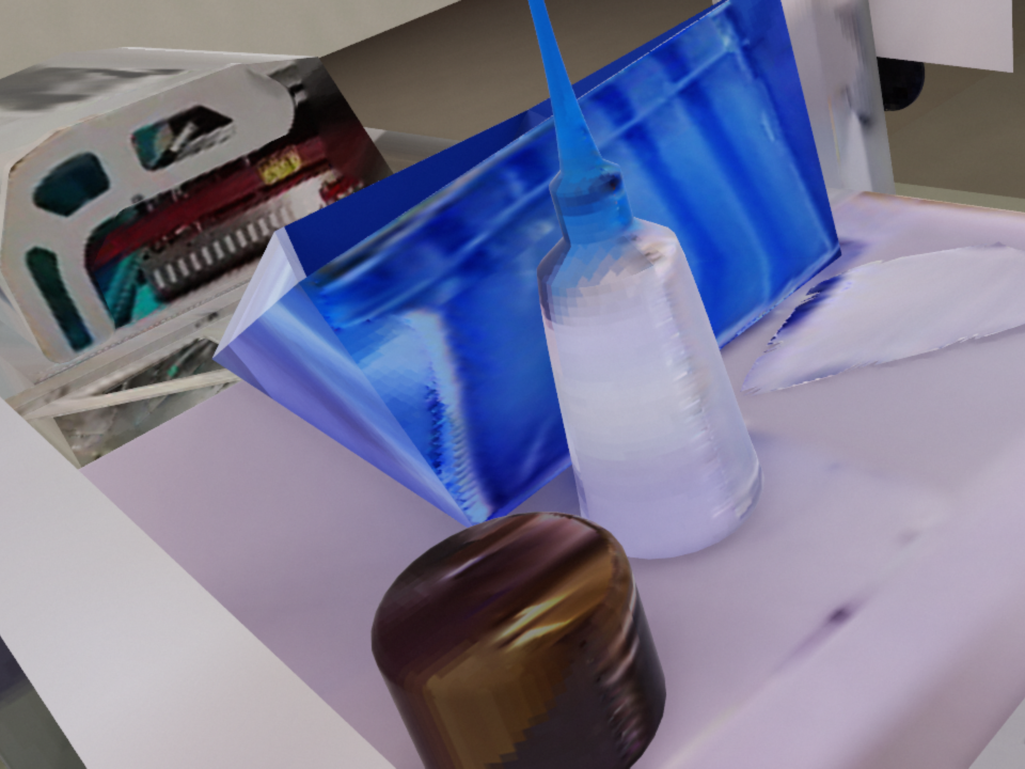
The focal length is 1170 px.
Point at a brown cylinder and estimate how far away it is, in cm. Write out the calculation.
Location: (515, 634)
Opposite edges: (371, 640), (653, 640)
Size in the image = 653 - 371 = 282 px
Physical size ~ 7.2 cm
Depth = focal length * physical size / size in the image = 1170 * 7.2 / 282 = 29.9 cm
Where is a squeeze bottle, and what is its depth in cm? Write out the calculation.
Location: (637, 465)
Opposite edges: (600, 241), (688, 553)
Size in the image = sqrt((688 - 600)**2 + (553 - 241)**2) = 324 px
Physical size ~ 10.3 cm
Depth = focal length * physical size / size in the image = 1170 * 10.3 / 324 = 37.2 cm
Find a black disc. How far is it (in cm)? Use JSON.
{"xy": [894, 77], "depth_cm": 59.7}
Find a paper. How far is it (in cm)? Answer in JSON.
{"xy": [863, 295], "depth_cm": 48.9}
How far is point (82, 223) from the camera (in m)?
1.652
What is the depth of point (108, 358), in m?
1.586
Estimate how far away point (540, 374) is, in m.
0.406
